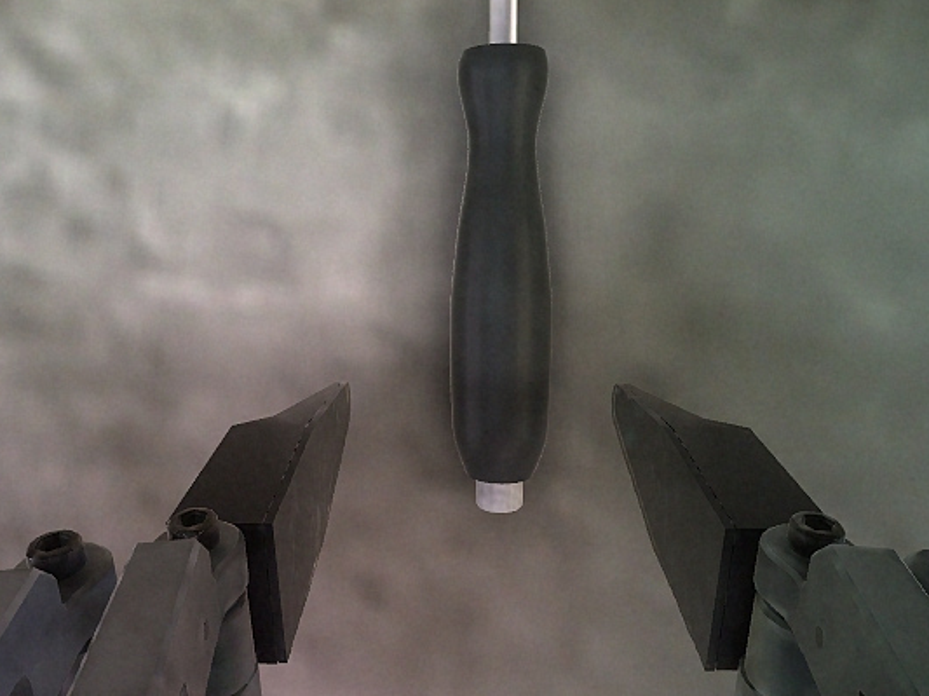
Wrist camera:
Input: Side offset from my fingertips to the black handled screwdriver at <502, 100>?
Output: 0.4 cm to the right
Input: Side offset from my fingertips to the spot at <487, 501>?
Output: 0.2 cm to the right
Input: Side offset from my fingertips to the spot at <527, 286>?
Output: 0.9 cm to the right
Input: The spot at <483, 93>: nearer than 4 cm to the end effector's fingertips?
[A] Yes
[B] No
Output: [B]
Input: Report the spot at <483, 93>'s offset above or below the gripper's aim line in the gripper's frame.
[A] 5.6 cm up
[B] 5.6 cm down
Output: [A]
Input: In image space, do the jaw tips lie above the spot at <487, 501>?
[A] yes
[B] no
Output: [A]
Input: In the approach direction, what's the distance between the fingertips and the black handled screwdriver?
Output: 1.6 cm
